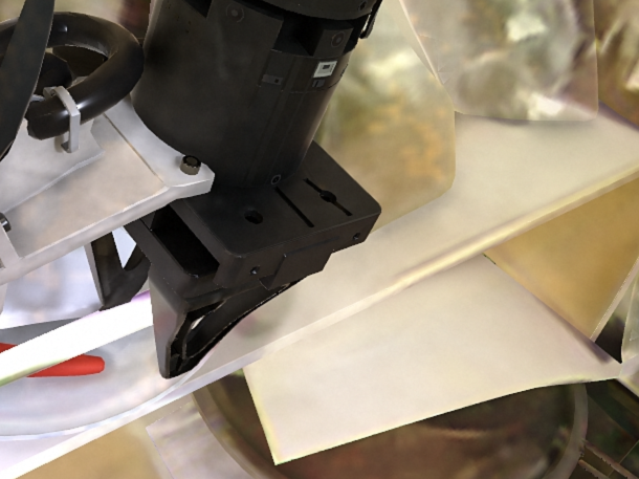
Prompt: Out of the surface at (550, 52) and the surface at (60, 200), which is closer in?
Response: The surface at (60, 200).

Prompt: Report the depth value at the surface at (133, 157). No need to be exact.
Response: Approximately 22 cm.

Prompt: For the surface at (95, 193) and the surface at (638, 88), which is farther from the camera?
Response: The surface at (638, 88).

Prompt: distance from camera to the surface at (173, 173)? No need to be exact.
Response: Approximately 22 cm.

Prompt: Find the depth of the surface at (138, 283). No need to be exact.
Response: Approximately 32 cm.

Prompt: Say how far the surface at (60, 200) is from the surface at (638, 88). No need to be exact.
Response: Approximately 55 cm.

